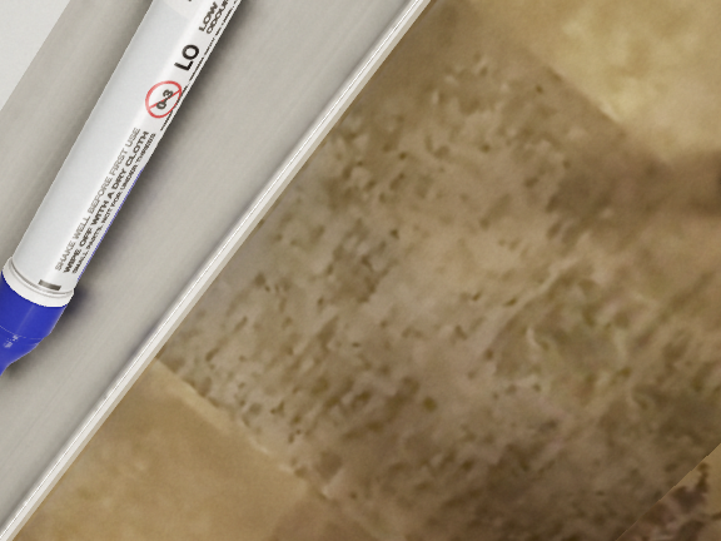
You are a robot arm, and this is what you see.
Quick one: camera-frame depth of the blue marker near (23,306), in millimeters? Approximately 230 millimeters.
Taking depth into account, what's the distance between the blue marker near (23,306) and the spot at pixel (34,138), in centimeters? Best guess: 3.7 centimeters.
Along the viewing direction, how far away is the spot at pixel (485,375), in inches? The camera is 43.6 inches from the spot at pixel (485,375).
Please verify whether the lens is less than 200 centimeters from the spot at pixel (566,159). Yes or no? Yes
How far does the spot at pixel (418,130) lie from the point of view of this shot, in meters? Its depth is about 1.055 meters.
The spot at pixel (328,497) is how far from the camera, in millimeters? Its depth is about 1186 millimeters.
